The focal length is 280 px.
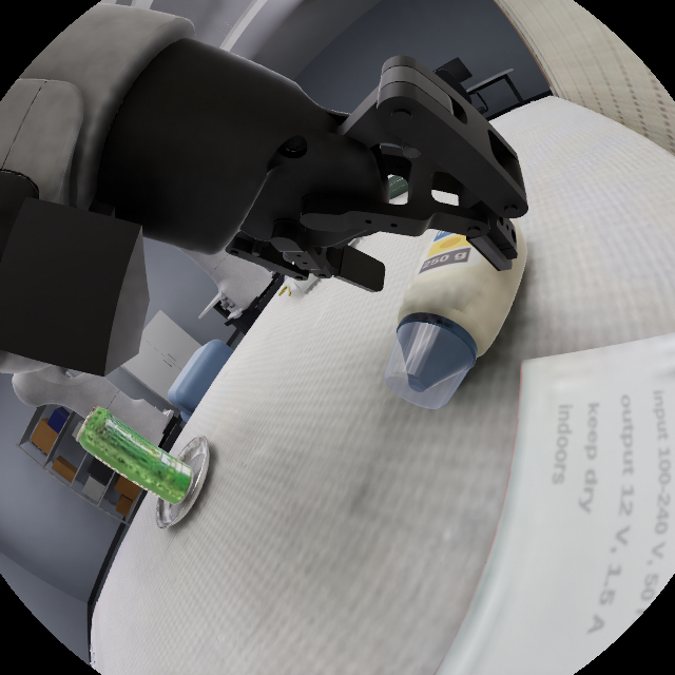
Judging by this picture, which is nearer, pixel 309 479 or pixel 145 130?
pixel 145 130

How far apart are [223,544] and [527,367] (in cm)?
24.0

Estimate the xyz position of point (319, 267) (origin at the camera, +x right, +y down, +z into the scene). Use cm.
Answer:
(-1.0, -3.7, 14.6)

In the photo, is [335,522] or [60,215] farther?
[335,522]

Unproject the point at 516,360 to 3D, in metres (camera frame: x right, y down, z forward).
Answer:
(0.090, 0.011, 0.123)

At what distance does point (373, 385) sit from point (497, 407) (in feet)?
0.300

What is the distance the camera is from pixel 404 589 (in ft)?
0.269

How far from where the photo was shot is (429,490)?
111 millimetres

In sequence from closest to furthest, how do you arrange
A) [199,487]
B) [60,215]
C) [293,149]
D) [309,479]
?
1. [60,215]
2. [293,149]
3. [309,479]
4. [199,487]

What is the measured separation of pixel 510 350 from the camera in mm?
129

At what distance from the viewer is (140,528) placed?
0.990ft

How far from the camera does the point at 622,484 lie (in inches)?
1.29

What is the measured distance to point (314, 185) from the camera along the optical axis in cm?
8.5

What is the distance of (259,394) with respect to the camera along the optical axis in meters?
0.316

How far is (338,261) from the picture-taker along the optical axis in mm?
171

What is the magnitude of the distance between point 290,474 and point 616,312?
223 mm

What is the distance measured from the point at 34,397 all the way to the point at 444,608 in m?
0.726

